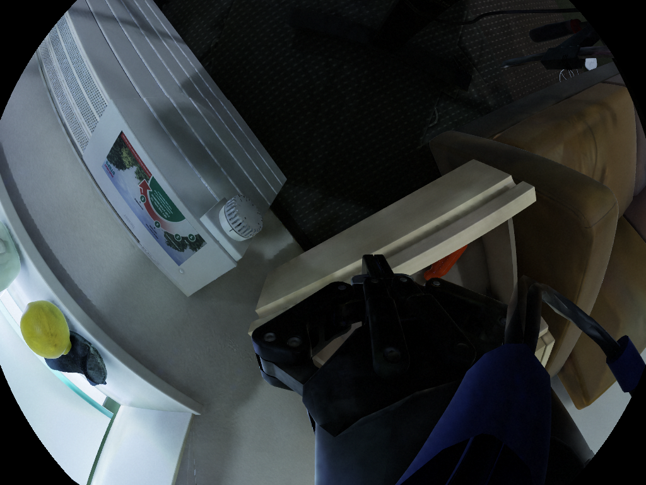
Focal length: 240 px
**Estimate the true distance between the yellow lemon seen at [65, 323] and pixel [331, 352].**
15.9 inches

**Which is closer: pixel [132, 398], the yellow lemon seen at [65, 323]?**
the yellow lemon seen at [65, 323]

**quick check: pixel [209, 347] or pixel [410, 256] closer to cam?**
pixel [410, 256]

